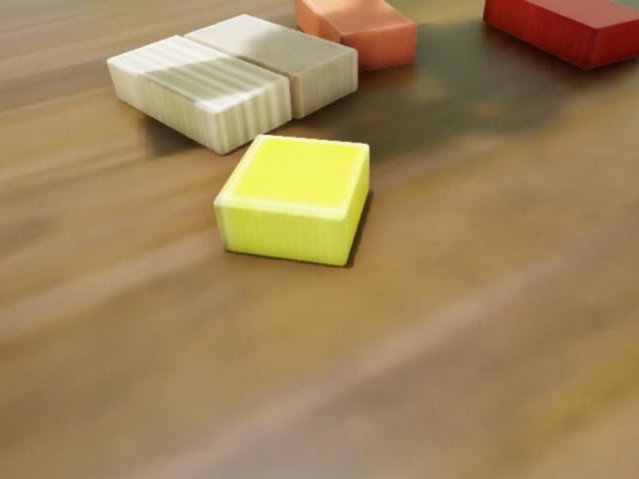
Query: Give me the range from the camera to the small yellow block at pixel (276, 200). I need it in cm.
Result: 12.0 cm
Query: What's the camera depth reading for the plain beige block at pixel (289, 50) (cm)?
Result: 18.5 cm
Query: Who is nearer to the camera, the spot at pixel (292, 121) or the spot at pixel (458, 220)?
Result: the spot at pixel (458, 220)
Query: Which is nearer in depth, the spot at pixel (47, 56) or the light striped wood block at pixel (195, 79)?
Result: the light striped wood block at pixel (195, 79)
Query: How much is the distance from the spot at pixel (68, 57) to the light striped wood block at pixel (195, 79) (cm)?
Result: 9.0 cm
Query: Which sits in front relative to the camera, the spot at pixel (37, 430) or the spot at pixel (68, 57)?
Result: the spot at pixel (37, 430)
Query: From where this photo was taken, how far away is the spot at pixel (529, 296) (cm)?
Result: 11.5 cm
